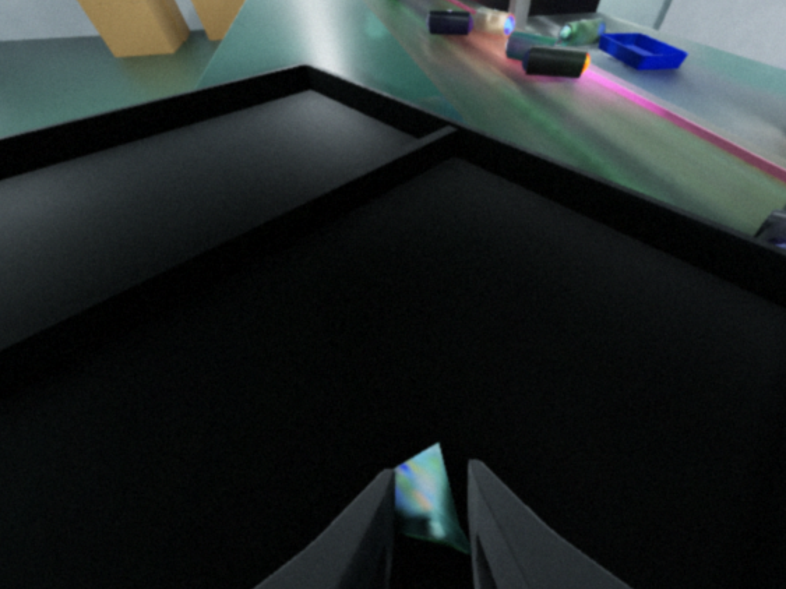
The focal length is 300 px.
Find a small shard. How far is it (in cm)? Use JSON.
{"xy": [423, 515], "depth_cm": 7.2}
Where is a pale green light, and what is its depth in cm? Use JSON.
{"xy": [582, 35], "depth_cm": 63.8}
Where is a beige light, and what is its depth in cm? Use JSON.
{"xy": [493, 17], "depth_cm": 71.6}
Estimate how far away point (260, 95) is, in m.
0.306
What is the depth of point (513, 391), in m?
0.122
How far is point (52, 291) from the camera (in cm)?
15.4
